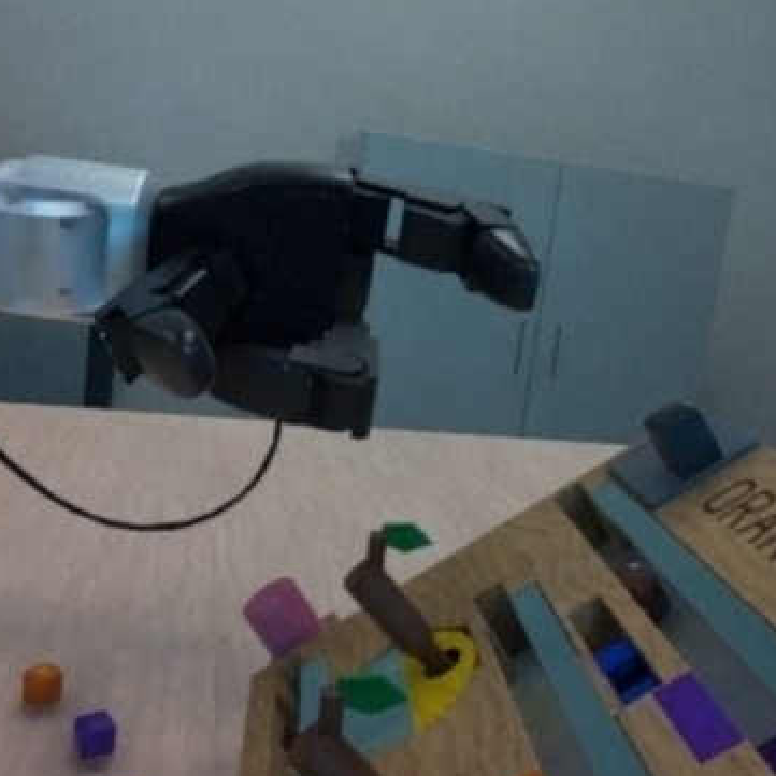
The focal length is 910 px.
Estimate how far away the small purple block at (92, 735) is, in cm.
34.9
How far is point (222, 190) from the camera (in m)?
0.330
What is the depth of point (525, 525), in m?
0.304
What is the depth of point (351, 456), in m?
0.856
